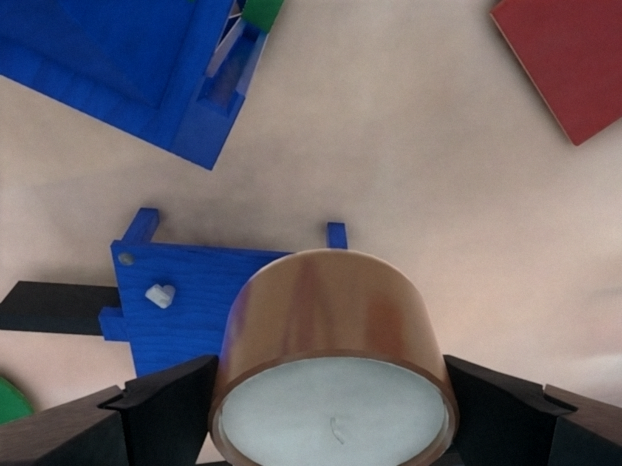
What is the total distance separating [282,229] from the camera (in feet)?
0.593

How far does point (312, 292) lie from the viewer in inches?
4.09

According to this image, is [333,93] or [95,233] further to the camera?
[95,233]

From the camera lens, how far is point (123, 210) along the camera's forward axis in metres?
0.175

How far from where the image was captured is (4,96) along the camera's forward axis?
0.149m

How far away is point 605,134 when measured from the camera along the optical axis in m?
0.158

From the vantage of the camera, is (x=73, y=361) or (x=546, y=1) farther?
(x=73, y=361)

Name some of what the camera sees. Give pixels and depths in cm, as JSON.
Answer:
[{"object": "candle", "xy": [335, 373], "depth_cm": 9.9}]

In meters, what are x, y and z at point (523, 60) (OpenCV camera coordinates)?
(0.066, -0.054, 0.138)

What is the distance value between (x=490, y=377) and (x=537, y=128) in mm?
100

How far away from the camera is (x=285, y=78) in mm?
146

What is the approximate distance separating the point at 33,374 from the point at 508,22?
0.872 feet

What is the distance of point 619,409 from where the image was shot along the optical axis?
0.075m

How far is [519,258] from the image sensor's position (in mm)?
190

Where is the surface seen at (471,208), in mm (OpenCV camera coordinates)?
(64, -10, 176)

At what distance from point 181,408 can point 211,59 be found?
7.1 centimetres

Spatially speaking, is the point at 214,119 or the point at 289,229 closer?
the point at 214,119

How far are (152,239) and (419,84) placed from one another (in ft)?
0.393
